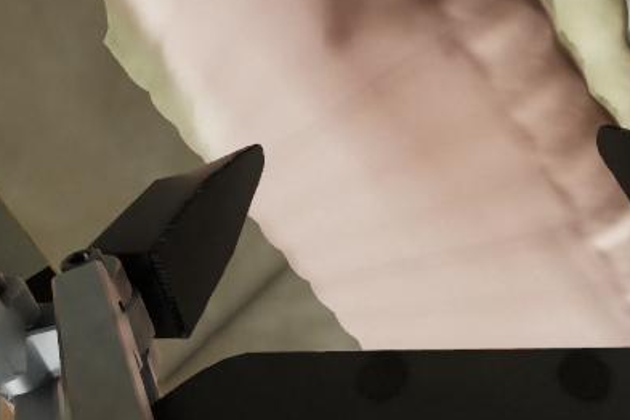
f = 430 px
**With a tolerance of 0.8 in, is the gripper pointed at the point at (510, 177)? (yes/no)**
No.

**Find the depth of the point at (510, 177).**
Approx. 6 in.

